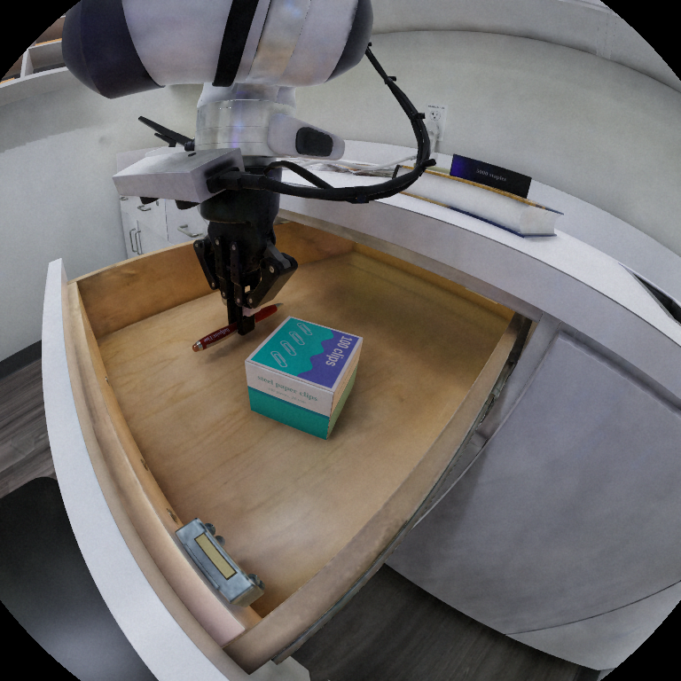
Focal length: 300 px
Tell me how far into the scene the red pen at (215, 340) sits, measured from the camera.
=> Roughly 281 millimetres.
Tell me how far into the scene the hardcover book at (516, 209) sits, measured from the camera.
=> Roughly 256 millimetres.
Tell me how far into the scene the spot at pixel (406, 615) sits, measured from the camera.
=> Roughly 550 millimetres.
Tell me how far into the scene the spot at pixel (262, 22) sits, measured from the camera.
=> Roughly 76 millimetres.
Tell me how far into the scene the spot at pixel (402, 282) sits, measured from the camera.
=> Roughly 505 millimetres.
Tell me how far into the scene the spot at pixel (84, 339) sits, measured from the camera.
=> Roughly 163 millimetres.
